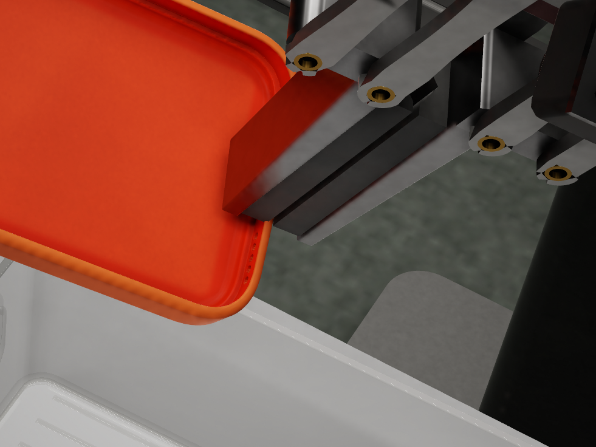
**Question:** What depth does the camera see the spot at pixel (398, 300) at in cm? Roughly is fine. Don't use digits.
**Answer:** one hundred fifty-one centimetres

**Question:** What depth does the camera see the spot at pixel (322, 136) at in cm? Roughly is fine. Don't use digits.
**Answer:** forty-eight centimetres

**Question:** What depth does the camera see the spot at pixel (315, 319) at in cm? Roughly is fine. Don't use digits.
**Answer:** one hundred fifty-four centimetres

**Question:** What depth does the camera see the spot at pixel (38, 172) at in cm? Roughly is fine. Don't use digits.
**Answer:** fifty centimetres

